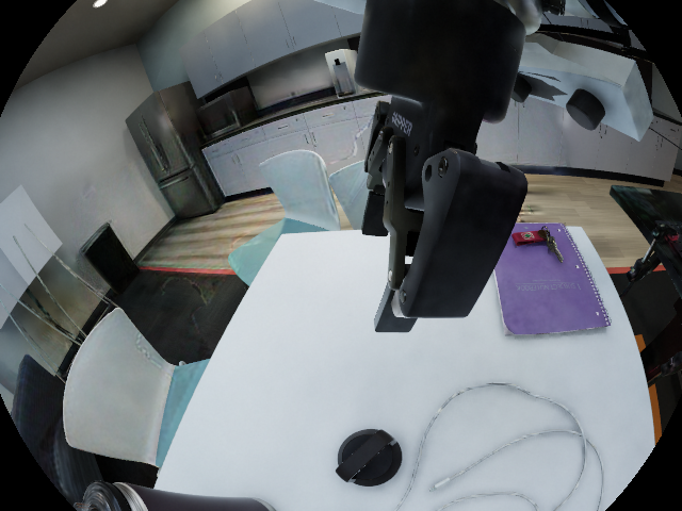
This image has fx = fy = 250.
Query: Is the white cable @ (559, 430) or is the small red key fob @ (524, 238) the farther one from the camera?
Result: small red key fob
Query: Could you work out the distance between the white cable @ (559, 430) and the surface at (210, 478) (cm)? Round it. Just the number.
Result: 48
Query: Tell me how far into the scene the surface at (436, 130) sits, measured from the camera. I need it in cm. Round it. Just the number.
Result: 8
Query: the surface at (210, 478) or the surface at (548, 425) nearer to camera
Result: surface at (548, 425)
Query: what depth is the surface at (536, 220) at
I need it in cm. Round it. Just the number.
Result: 142
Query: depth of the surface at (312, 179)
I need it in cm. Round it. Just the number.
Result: 103
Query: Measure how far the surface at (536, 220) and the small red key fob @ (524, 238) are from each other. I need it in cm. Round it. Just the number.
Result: 147
